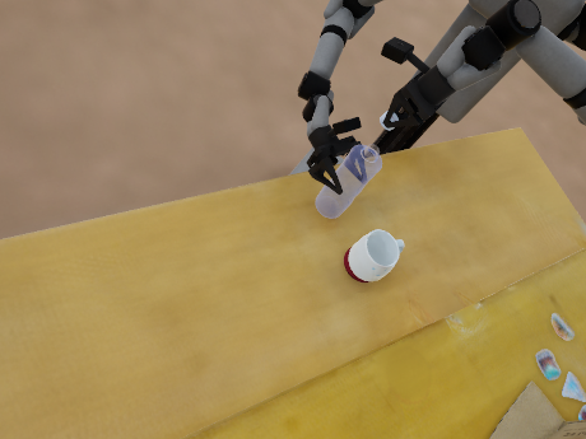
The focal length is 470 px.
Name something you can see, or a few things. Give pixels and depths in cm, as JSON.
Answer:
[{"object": "sticker", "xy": [563, 325], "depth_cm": 109.6}, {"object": "white mug", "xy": [366, 251], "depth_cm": 94.5}, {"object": "translucent water bottle", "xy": [350, 178], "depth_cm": 92.9}]

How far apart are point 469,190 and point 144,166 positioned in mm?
1215

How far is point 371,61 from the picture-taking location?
258.7 cm

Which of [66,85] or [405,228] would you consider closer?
[405,228]

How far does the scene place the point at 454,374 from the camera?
3.100ft

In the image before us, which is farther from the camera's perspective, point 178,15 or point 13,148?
point 178,15

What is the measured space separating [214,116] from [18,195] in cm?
82.6

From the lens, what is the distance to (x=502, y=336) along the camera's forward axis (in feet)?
3.369

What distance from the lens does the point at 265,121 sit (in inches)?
84.43

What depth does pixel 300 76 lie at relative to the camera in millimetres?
2349

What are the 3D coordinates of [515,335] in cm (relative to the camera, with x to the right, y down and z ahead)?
(49.9, 26.0, 104.0)

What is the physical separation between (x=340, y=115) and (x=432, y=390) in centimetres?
164.6

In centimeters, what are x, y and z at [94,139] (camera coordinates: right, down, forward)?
(-76.6, -31.1, 182.7)

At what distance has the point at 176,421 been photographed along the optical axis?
0.795 meters

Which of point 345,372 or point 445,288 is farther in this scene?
point 445,288

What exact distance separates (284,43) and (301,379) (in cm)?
195.6

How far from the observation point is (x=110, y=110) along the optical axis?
1.908m

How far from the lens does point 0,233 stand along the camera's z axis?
1.563 m
